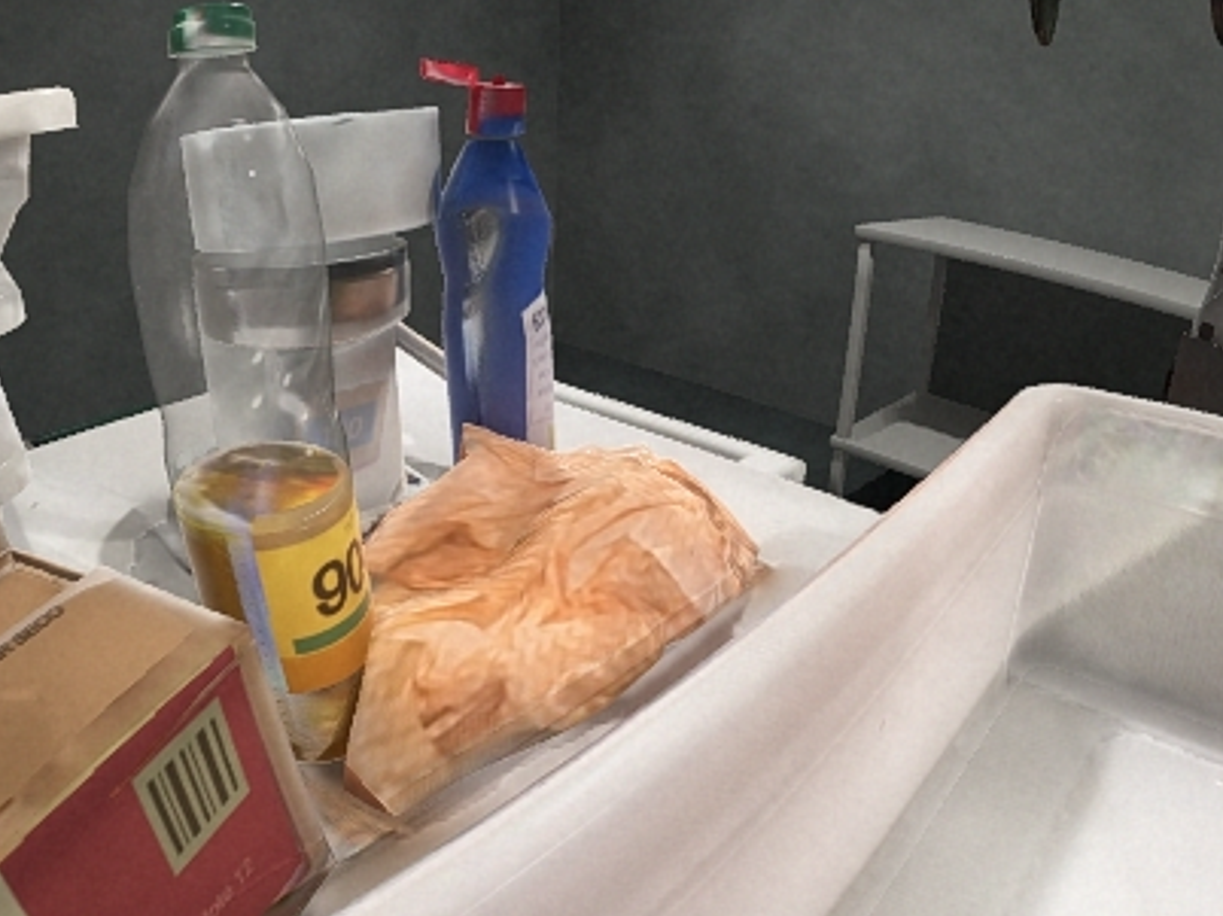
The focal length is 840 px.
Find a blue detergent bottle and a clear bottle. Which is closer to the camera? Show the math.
Blue detergent bottle: at (497, 229), depth ≈ 43.7 cm
Clear bottle: at (260, 384), depth ≈ 25.6 cm
Compare the depths: 25.6 < 43.7
Answer: clear bottle
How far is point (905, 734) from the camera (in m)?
0.290
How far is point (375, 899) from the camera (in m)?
0.130
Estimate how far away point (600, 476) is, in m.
0.410
